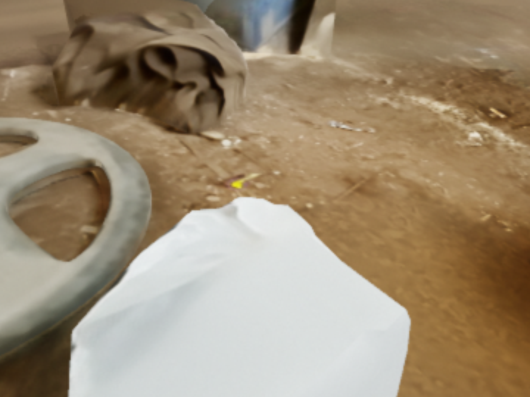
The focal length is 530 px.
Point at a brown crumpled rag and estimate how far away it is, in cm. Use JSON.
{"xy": [167, 53], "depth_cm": 74.8}
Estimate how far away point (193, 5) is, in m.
0.950
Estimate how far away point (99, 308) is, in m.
0.333
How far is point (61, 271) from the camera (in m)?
0.486
